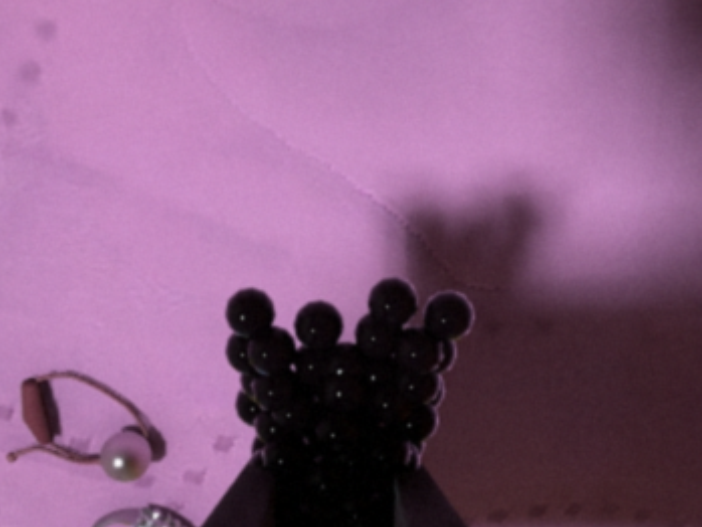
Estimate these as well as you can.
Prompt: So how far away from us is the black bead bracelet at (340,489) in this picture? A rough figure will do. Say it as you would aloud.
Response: eleven centimetres

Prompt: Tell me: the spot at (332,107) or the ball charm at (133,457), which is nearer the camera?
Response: the spot at (332,107)

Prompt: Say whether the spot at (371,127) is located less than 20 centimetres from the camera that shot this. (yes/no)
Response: yes

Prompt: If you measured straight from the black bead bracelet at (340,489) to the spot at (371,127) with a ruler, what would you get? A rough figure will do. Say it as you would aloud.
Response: seven centimetres

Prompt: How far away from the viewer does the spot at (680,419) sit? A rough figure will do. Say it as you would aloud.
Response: eighteen centimetres

